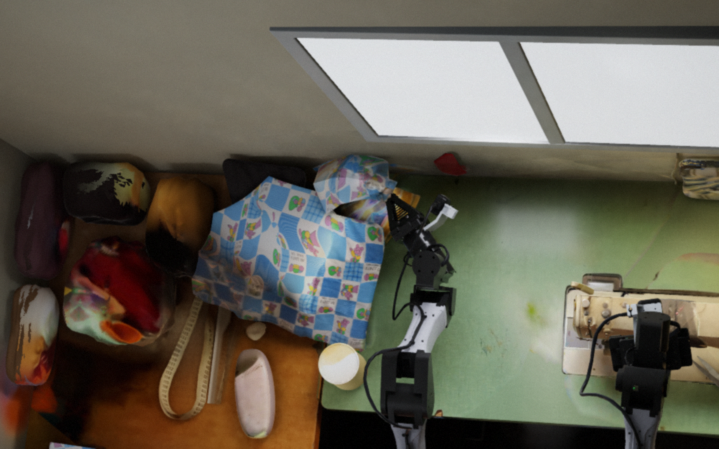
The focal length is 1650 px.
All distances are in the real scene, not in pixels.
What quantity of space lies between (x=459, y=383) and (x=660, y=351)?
25.78 inches

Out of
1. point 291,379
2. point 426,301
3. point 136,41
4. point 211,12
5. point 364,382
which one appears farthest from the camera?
point 291,379

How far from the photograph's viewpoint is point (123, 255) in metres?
3.533

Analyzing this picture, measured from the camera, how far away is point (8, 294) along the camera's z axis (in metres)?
3.560

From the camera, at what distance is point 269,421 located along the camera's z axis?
3.422m

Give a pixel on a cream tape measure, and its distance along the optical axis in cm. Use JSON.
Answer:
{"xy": [204, 379], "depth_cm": 351.2}

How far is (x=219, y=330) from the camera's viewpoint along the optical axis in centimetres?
353.2

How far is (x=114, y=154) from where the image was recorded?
355.0cm

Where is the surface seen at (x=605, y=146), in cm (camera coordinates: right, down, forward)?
(46.3, -14.6, 309.5)

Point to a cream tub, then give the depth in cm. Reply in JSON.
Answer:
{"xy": [338, 367], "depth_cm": 333.2}

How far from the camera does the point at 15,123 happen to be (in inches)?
132.17

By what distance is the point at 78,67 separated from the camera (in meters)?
2.937

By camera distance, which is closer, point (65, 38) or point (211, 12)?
point (211, 12)

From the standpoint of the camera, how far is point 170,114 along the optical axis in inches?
125.56

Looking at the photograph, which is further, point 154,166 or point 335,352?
point 154,166

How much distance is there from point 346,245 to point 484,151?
0.344 metres

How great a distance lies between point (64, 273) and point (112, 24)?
109.6cm

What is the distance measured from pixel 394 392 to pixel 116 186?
2.684ft

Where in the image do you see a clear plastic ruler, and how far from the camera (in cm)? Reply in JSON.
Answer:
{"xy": [216, 361], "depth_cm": 351.8}

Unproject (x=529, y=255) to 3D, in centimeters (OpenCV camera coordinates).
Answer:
(35.2, 6.5, 340.0)
